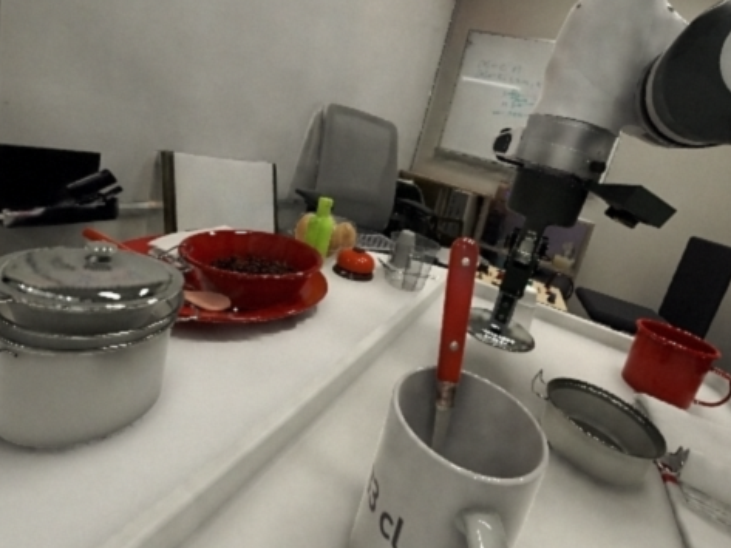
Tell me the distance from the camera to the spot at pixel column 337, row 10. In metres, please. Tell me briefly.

Depth: 1.547 m.

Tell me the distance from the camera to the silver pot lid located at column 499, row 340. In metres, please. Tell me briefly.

Depth: 0.397 m.

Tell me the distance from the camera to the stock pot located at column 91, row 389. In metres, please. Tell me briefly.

Depth: 0.251 m.

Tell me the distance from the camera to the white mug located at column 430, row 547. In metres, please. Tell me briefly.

Depth: 0.177 m.

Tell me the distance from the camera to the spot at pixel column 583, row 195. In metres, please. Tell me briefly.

Depth: 0.344 m.

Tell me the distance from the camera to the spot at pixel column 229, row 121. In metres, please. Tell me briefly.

Depth: 1.344 m.

